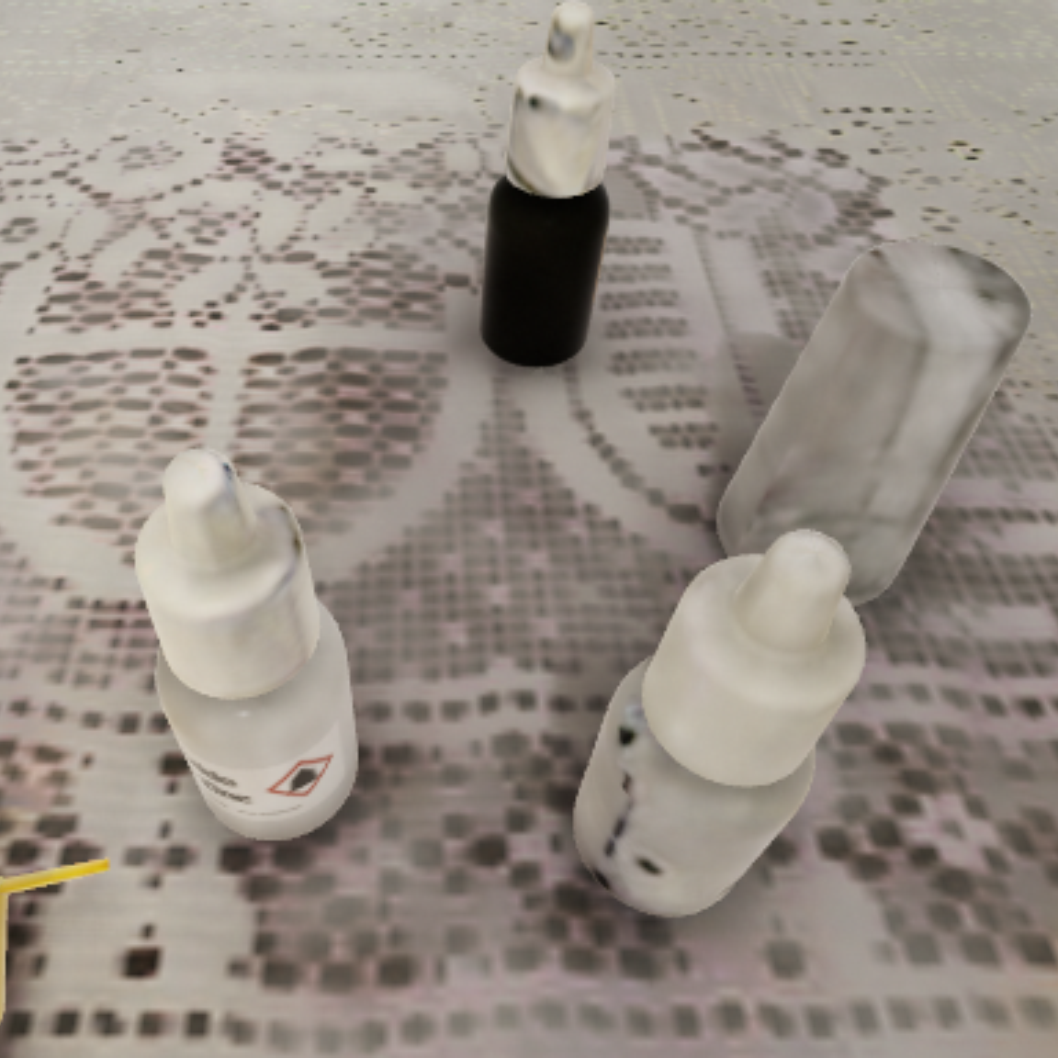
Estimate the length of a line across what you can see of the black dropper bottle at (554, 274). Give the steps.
Actual size ≈ 2.3 cm
Edges: (482, 268), (599, 278)
Size in pixels = √((599 − 482)² + (278 − 268)²) = 117 px
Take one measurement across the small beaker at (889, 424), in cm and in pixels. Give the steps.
Actual size ≈ 2.6 cm
Edges: (791, 372), (958, 461)
Size in pixels = √((958 − 791)² + (461 − 372)²) = 189 px
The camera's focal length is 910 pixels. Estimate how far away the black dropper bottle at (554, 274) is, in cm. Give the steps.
Depth = focal length × actual size ÷ size in pixels = 910 × 2.3 ÷ 117 = 17.9 cm
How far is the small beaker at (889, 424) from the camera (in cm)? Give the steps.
Depth = focal length × actual size ÷ size in pixels = 910 × 2.6 ÷ 189 = 12.5 cm
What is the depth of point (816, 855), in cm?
12.9
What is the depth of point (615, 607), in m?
0.155
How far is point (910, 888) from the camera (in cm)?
12.6
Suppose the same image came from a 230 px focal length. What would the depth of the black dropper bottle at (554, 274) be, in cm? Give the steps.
Depth = focal length × actual size ÷ size in pixels = 230 × 2.3 ÷ 117 = 4.5 cm
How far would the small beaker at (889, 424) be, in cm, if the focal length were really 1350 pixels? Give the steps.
Depth = focal length × actual size ÷ size in pixels = 1350 × 2.6 ÷ 189 = 18.6 cm
